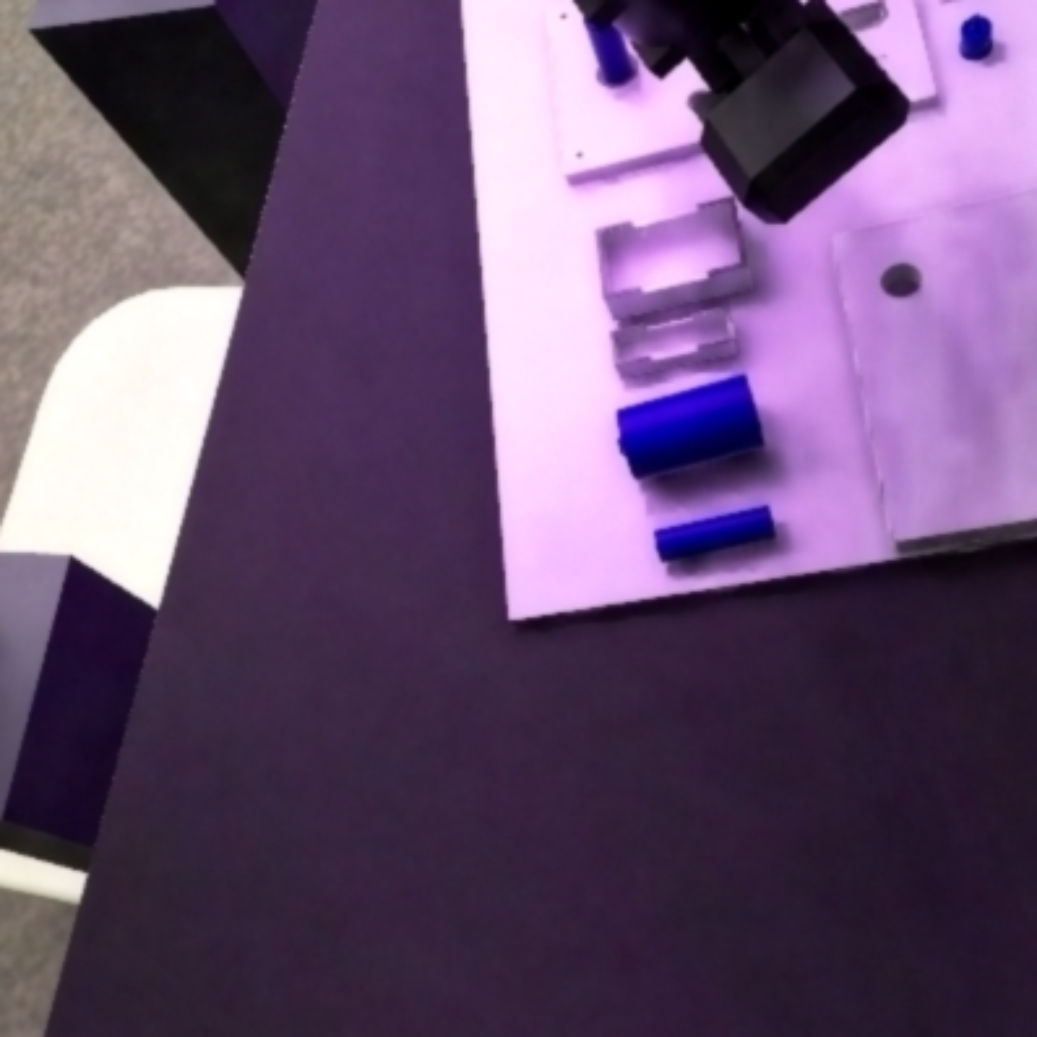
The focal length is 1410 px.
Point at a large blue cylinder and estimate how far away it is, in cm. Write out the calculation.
Position in the image: (736, 426)
Opposite edges: (620, 447), (757, 409)
Size in pixels = √((757 - 620)² + (447 - 409)²) = 142 px
Actual size ≈ 5.9 cm
Distance = focal length × actual size / size in pixels = 1410 × 5.9 / 142 = 58.6 cm
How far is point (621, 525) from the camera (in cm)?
62.8
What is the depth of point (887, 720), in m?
0.56
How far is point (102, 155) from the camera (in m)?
2.07
